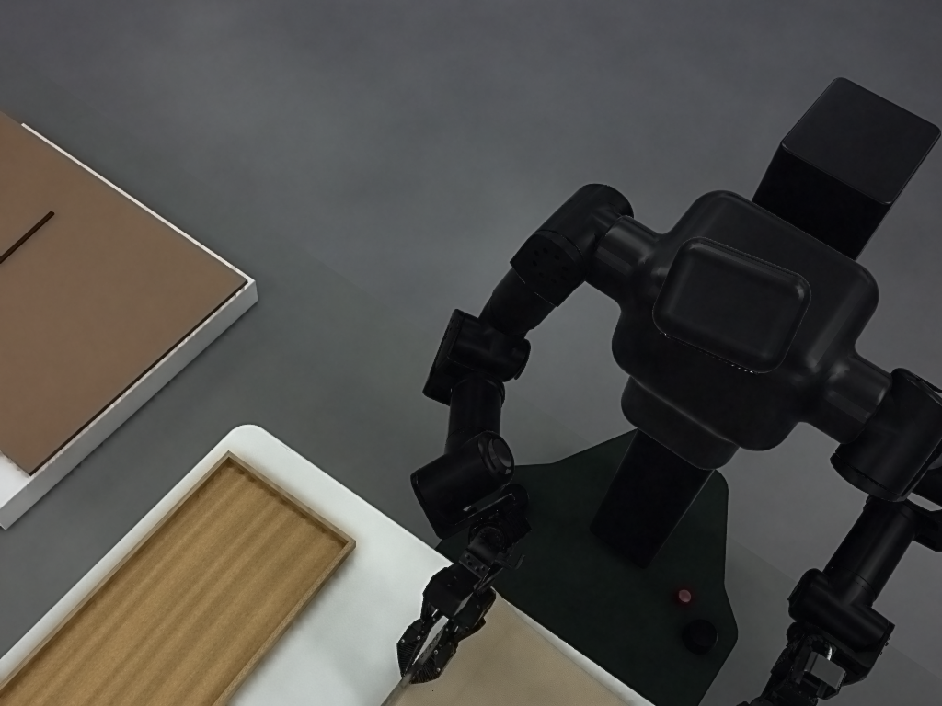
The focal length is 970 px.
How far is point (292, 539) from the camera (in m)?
1.51
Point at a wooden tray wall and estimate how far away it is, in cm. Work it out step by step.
Location: (312, 515)
Opposite edges: (229, 455), (349, 541)
Size in pixels = √((349 − 229)² + (541 − 455)²) = 148 px
True size ≈ 24.3 cm
Depth = focal length × true size / size in pixels = 970 × 24.3 / 148 = 159.3 cm
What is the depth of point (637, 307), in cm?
116.9
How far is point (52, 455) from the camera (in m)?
2.28
